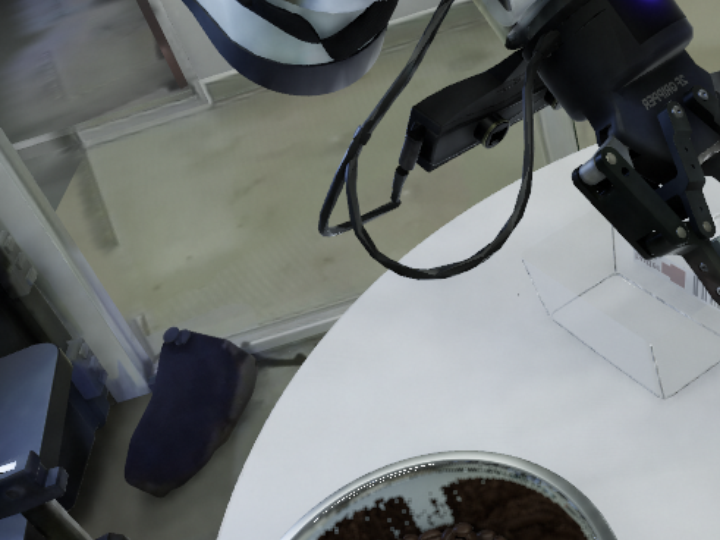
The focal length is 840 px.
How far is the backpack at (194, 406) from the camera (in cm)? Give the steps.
Actual size ~ 32.6 cm
Opposite edges: (167, 494), (216, 337)
Apparent size = sqrt((216 - 167)**2 + (494 - 337)**2) = 164 px
Depth = focal length * actual size / apparent size = 840 * 32.6 / 164 = 167.0 cm
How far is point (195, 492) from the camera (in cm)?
167.6
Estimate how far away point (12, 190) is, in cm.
164.3
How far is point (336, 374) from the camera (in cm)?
68.0
